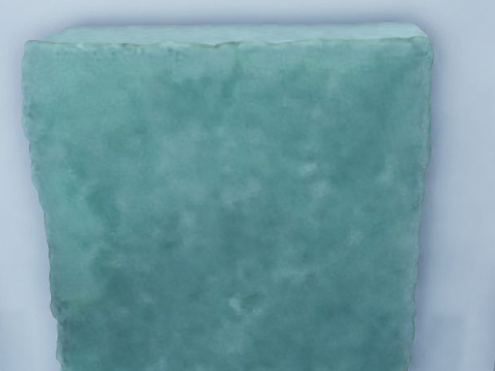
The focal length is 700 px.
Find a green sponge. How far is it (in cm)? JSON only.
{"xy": [183, 203], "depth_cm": 10.8}
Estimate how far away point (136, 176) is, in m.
0.107
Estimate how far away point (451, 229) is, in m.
0.131
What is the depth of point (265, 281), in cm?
11.4
